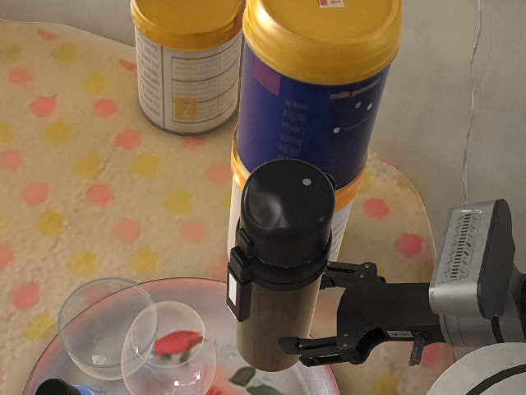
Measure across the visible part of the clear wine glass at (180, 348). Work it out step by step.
True size ≈ 7.7 cm
Endpoints: (122, 348), (214, 348)
Size in pixels = 214 - 122 = 92 px
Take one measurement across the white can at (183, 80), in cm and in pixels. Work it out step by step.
True size ≈ 12.2 cm
Endpoints: (138, 80), (238, 82)
Size in pixels = √((238 - 138)² + (82 - 80)²) = 100 px
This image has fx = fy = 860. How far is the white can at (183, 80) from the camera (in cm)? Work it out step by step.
Distance = focal length × true size / size in pixels = 860 × 12.2 / 100 = 104.9 cm
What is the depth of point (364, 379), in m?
0.911
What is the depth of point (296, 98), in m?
0.694
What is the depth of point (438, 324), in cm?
68.6
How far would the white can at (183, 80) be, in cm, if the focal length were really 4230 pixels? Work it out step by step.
Distance = focal length × true size / size in pixels = 4230 × 12.2 / 100 = 516.1 cm
